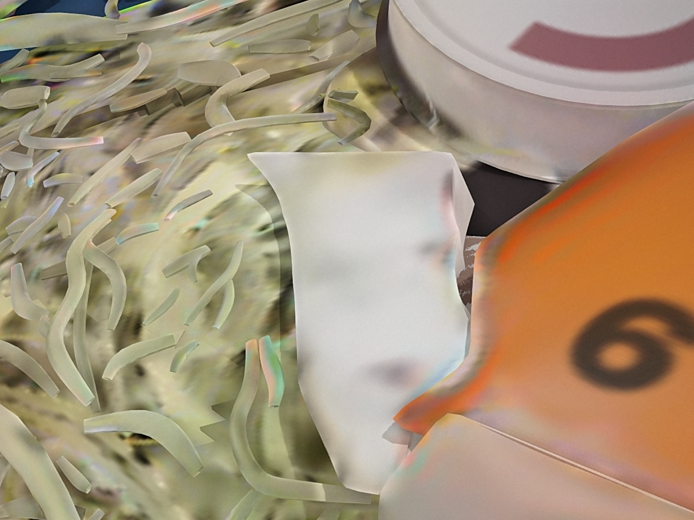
Which is farther away in this picture, the spot at pixel (237, 441) or the spot at pixel (466, 10)?
Answer:
the spot at pixel (466, 10)
Find the real distance, not the image one, between the spot at pixel (87, 117) and the spot at pixel (682, 54). Answer in millimeters.
Answer:
162 mm
How far does the camera sit from the spot at pixel (87, 117) (millimeters)?
Answer:
347 mm
